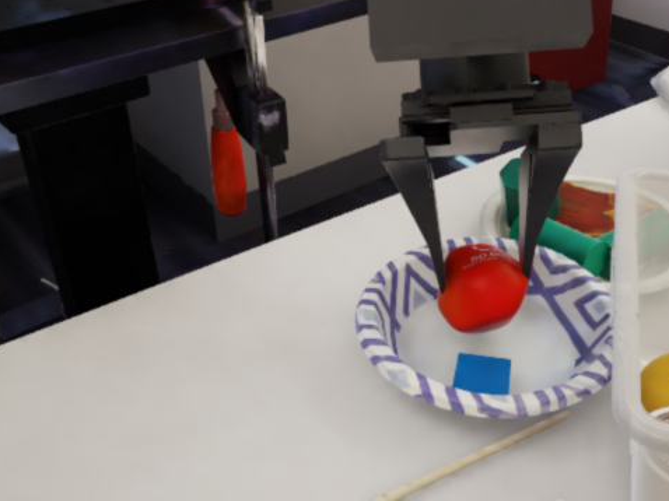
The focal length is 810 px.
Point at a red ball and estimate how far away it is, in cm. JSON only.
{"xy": [483, 273], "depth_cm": 44.4}
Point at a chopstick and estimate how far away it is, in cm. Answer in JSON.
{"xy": [393, 497], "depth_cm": 38.5}
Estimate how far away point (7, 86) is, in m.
0.433
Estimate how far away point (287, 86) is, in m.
1.818
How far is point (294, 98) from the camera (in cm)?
184.7
